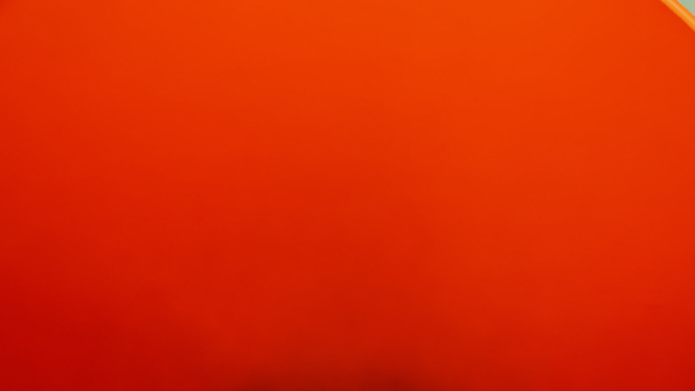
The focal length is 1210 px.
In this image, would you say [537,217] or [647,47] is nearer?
[647,47]

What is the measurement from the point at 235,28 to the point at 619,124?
4.2 centimetres

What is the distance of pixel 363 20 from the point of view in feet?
0.426

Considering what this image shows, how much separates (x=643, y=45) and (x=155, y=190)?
62mm

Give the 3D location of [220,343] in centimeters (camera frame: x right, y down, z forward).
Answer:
(-1.9, 2.2, 18.2)

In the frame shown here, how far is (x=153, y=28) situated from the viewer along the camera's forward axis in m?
0.124

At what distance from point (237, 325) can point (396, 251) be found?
28 mm

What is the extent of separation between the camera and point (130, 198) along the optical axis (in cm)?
14.4

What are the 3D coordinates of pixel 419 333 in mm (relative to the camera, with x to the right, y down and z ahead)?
(11, 21, 188)

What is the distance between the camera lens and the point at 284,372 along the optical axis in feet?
0.654

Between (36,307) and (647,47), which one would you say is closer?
(647,47)

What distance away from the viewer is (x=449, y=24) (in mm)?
127

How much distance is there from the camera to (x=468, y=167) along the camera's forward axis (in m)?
0.148

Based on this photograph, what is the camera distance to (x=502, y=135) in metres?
0.139

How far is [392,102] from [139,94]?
0.030 metres

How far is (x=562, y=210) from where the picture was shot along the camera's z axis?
142 millimetres

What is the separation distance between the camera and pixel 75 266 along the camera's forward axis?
0.142 meters

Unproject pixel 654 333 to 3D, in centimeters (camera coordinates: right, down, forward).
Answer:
(3.4, 1.5, 13.4)

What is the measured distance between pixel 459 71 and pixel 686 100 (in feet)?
0.098
